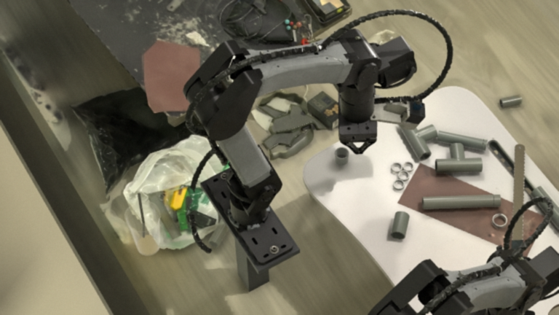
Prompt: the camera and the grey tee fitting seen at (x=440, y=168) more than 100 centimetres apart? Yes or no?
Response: yes

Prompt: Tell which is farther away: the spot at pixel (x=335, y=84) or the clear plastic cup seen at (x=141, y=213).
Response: the clear plastic cup seen at (x=141, y=213)

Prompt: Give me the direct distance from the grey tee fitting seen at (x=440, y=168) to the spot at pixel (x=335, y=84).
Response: approximately 33 centimetres

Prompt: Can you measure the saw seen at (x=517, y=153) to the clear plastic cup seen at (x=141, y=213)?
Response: approximately 70 centimetres

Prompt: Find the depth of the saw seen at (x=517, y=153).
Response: approximately 234 centimetres

